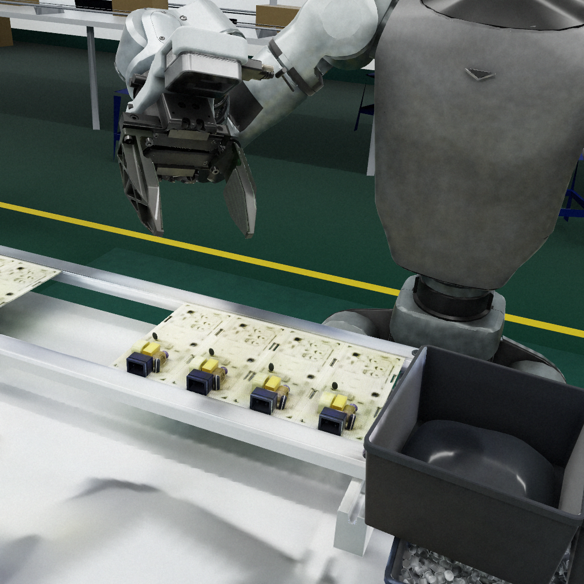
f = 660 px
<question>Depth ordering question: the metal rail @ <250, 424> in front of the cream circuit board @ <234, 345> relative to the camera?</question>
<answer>yes</answer>
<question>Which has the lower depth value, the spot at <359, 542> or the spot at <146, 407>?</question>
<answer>the spot at <359, 542></answer>
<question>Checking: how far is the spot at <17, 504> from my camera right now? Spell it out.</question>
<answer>fifty-five centimetres</answer>
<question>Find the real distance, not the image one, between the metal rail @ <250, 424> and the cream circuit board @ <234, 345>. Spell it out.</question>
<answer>thirteen centimetres</answer>
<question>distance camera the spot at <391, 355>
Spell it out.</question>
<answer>sixty-eight centimetres</answer>
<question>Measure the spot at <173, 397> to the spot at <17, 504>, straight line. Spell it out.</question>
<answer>fifteen centimetres</answer>
